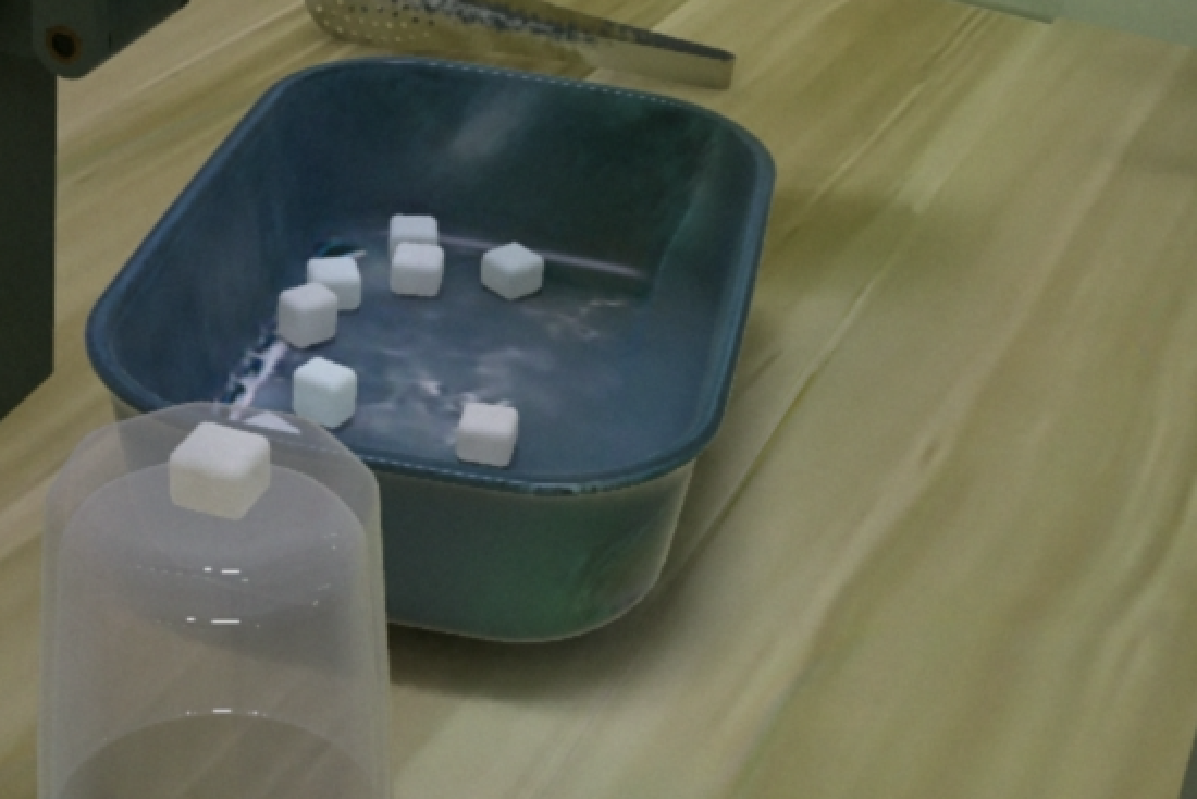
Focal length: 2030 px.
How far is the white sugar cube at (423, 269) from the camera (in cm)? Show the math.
Real size ≈ 1.7 cm
Endpoints: (391, 266), (443, 271)
Size in pixels = sqrt((443 - 391)^2 + (271 - 266)^2) = 52 px
Distance from the camera = focal length * real size / size in pixels = 2030 * 1.7 / 52 = 66.4 cm
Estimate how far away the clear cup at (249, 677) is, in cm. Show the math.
Real size ≈ 7.3 cm
Endpoints: (39, 677), (389, 677)
Size in pixels = 389 - 39 = 350 px
Distance from the camera = focal length * real size / size in pixels = 2030 * 7.3 / 350 = 42.3 cm
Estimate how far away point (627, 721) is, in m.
0.506
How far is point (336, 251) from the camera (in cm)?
69.3
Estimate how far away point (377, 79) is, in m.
0.683
